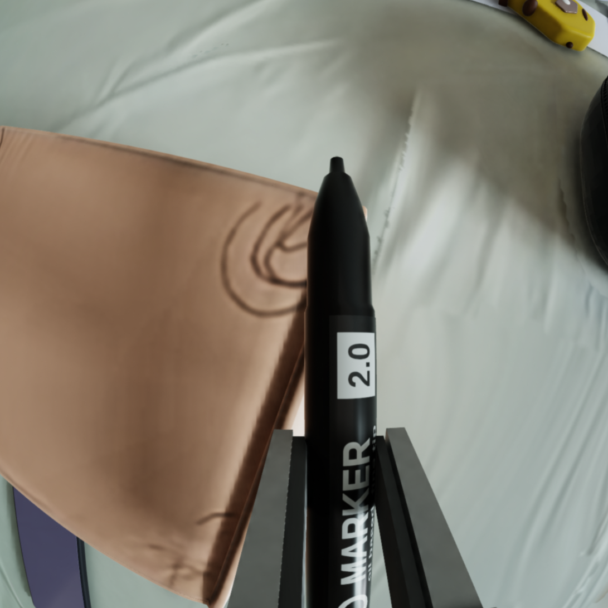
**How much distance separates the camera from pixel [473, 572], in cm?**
18.1 centimeters

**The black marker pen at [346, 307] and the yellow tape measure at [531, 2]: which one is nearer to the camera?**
the black marker pen

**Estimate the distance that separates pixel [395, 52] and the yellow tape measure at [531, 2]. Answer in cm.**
15.7 centimeters

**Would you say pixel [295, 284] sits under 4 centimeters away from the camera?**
no

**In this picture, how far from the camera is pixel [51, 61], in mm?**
254 millimeters

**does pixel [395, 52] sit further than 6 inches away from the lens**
yes

